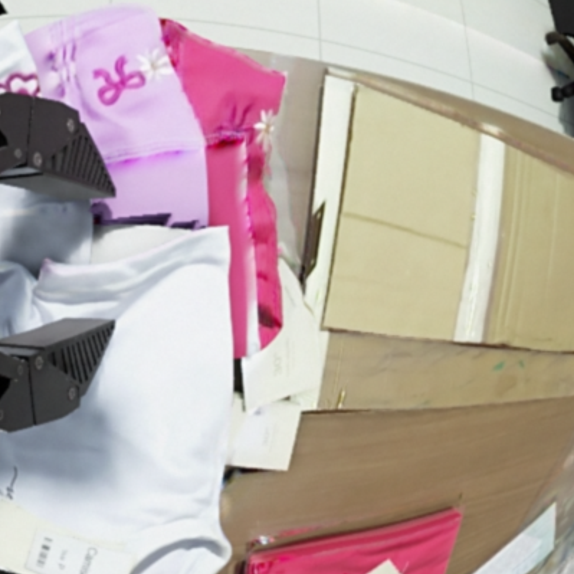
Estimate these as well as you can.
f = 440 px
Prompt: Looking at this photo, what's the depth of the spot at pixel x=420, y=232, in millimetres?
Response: 340 mm

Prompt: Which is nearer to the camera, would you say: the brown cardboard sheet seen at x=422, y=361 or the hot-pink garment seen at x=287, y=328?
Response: The hot-pink garment

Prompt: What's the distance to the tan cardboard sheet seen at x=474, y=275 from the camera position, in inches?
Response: 14.3 in

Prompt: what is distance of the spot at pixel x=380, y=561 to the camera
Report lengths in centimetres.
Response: 34.1 cm

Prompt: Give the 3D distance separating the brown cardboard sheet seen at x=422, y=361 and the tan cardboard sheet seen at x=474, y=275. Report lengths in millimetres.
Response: 89 mm

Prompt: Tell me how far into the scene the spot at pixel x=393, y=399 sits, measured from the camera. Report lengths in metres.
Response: 0.352 m

